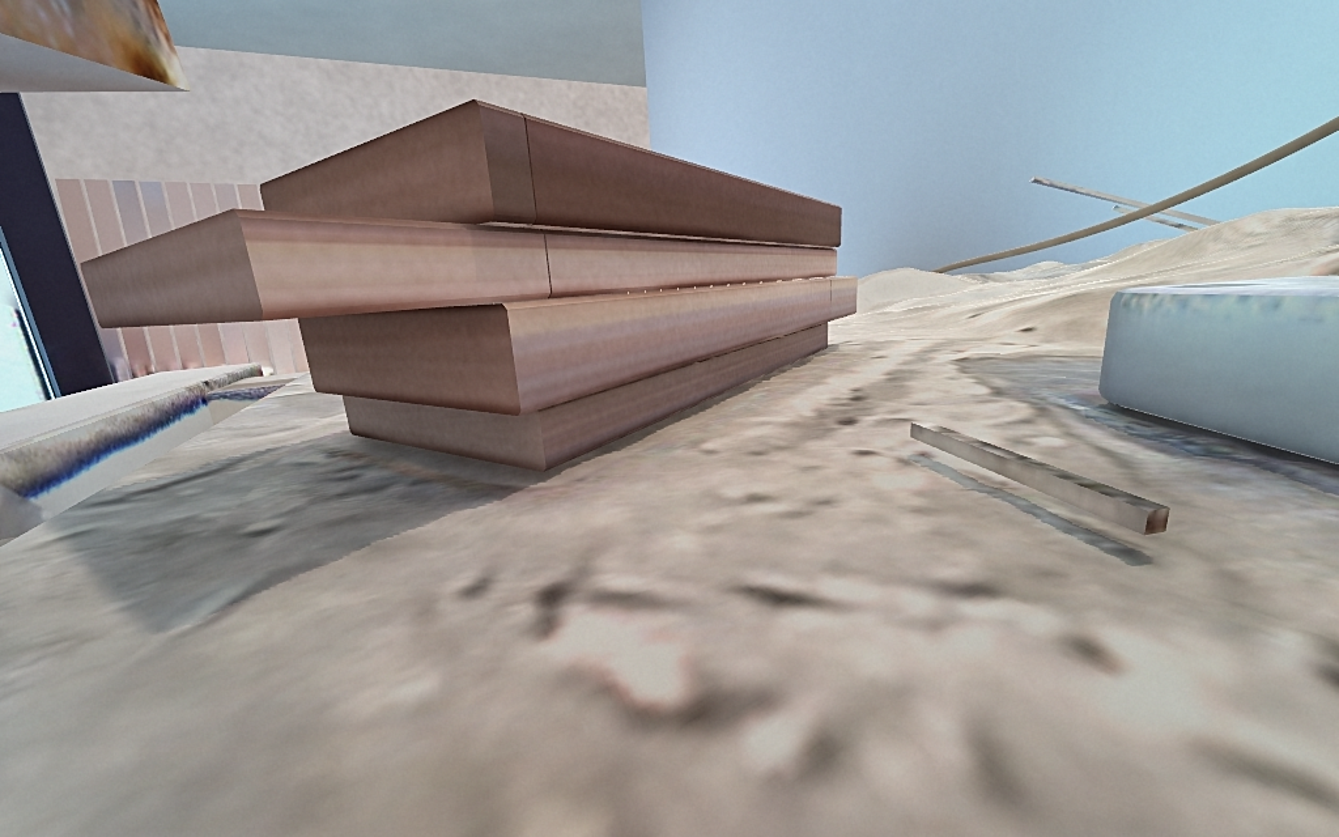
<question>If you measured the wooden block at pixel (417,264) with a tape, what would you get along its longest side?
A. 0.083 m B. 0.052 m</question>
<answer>A</answer>
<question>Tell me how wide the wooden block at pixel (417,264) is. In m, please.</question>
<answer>0.012 m.</answer>
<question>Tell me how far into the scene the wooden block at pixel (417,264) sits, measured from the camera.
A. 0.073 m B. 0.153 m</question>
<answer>A</answer>
